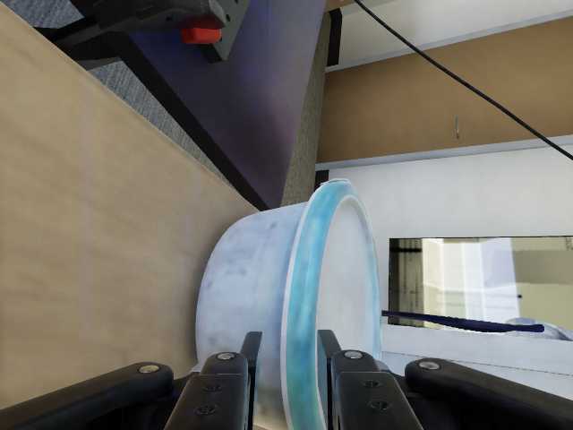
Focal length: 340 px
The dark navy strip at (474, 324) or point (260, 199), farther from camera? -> The dark navy strip at (474, 324).
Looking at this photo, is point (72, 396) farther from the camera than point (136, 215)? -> No.
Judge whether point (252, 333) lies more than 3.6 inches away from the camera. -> Yes.
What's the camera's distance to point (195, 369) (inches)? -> 4.0 inches.
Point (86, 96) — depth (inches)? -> 5.7 inches.
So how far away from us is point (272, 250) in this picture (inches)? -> 7.3 inches.
